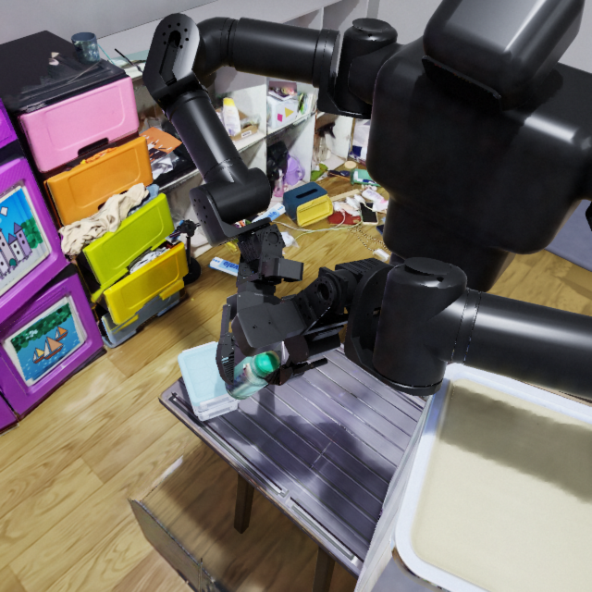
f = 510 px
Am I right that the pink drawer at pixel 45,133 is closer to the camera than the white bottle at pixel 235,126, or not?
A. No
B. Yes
B. Yes
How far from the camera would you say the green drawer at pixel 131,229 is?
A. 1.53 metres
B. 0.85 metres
A. 1.53 metres
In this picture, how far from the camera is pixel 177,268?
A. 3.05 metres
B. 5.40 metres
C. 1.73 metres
C. 1.73 metres
